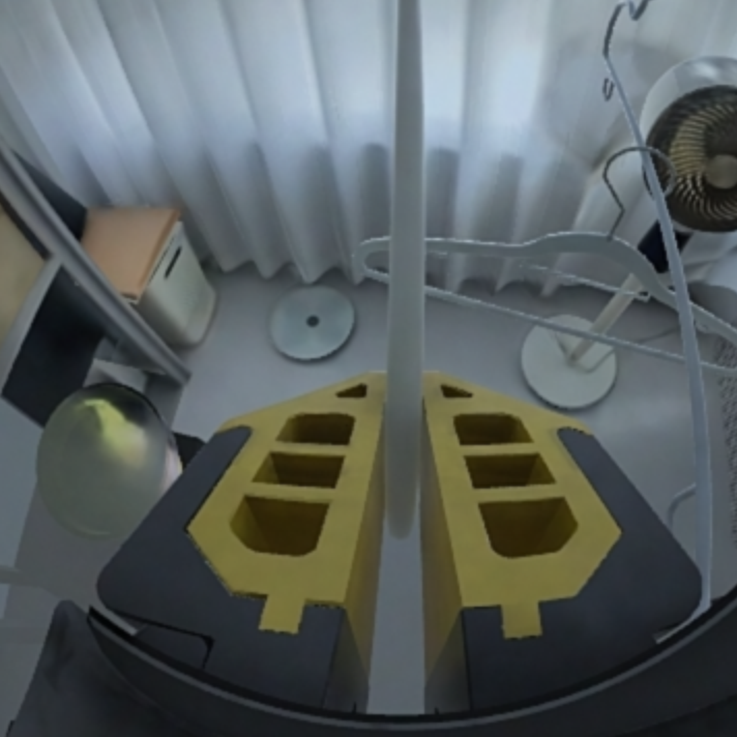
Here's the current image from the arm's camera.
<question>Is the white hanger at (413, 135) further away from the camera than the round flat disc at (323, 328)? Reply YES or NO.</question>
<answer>NO</answer>
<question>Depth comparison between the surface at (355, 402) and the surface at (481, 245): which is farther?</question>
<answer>surface at (481, 245)</answer>
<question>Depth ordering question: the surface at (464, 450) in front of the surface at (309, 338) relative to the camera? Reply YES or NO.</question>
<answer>YES</answer>
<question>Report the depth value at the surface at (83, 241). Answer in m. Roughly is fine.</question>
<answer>1.3</answer>
